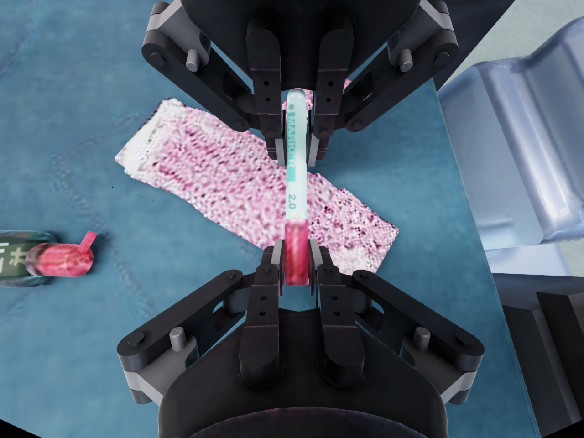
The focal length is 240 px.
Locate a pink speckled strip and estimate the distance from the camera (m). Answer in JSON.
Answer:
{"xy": [224, 199], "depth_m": 0.235}

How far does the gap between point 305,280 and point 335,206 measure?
0.311 ft

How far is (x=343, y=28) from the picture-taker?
0.263 ft

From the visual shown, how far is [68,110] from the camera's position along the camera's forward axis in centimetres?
25.4

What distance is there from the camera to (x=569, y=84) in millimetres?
264

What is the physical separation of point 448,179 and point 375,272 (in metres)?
0.124

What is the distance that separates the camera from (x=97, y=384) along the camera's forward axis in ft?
0.676

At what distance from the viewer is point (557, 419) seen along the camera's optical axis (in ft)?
0.707

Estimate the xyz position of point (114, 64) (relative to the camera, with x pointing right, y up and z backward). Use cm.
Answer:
(-19.7, 17.2, -26.5)

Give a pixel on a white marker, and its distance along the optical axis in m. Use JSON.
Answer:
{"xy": [292, 173], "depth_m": 0.171}

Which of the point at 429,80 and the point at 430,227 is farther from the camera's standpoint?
the point at 429,80

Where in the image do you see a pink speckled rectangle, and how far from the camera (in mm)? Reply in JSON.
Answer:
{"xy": [332, 211], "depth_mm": 230}

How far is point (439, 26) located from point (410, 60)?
0.014 meters

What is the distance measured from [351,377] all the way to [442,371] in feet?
0.125

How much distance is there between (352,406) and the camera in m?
0.066

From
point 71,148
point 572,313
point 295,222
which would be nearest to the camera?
point 295,222

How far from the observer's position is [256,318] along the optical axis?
0.089m

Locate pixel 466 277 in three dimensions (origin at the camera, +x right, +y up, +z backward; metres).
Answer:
(0.164, -0.055, -0.224)

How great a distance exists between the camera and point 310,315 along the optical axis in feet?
0.324

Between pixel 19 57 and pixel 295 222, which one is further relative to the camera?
pixel 19 57
